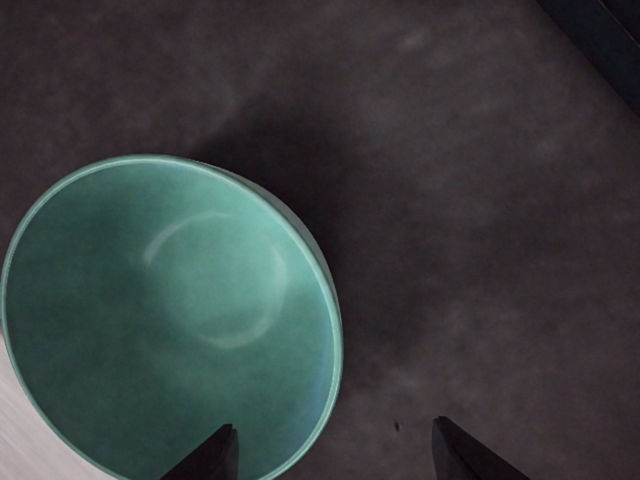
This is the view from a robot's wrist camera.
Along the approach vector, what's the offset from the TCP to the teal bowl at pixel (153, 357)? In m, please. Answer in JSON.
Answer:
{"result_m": 0.111}
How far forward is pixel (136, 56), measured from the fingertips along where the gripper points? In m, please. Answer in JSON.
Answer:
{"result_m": 0.127}
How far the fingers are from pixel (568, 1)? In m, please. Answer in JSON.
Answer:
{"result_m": 0.157}
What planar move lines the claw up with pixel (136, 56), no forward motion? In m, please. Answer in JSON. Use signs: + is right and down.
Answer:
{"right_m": -0.075, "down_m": -0.091}
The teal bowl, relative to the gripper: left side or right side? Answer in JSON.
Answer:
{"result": "left"}
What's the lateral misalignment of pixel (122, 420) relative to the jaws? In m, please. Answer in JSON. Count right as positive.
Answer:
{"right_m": -0.079}
